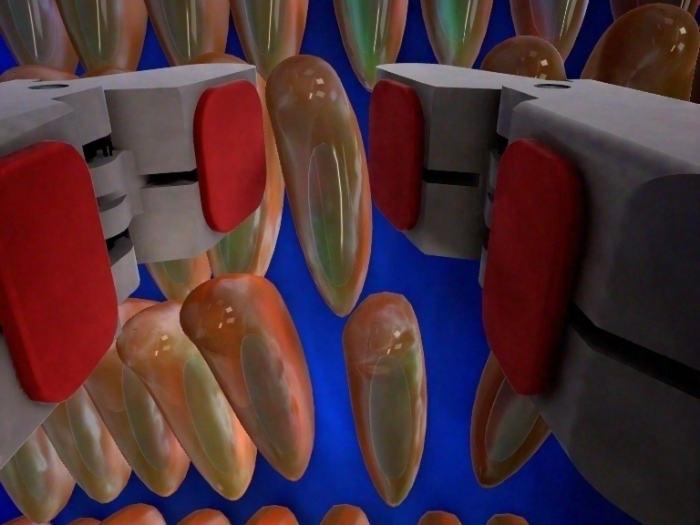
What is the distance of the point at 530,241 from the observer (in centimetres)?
6.2

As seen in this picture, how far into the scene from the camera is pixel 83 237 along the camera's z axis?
7.0cm

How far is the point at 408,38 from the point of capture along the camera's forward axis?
20.2 cm

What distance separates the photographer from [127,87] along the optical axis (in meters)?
0.096

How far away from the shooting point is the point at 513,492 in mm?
220

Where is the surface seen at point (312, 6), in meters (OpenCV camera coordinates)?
(-0.015, -0.099, 0.206)

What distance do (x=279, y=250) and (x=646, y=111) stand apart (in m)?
0.169

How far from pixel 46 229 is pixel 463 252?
7.6 cm

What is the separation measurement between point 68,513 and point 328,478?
0.132 meters

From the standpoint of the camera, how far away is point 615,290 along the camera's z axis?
51mm

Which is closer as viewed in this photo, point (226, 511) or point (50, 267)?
point (50, 267)

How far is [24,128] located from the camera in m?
0.062

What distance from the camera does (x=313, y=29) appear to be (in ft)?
0.680

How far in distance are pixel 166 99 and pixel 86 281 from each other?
0.041 metres

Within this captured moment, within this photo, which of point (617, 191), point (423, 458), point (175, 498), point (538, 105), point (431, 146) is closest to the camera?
point (617, 191)

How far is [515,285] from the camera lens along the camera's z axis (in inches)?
2.66

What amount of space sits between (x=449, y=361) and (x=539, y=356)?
6.23 inches

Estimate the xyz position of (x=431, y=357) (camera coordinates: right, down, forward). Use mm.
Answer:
(33, 39, 217)

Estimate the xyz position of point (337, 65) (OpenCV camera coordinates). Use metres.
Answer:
(-0.005, -0.077, 0.208)

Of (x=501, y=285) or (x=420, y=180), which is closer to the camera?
(x=501, y=285)

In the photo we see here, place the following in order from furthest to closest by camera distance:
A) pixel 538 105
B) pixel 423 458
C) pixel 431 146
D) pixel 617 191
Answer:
pixel 423 458, pixel 431 146, pixel 538 105, pixel 617 191

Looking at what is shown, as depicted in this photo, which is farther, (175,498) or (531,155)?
(175,498)

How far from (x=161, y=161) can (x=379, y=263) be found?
12.5 cm
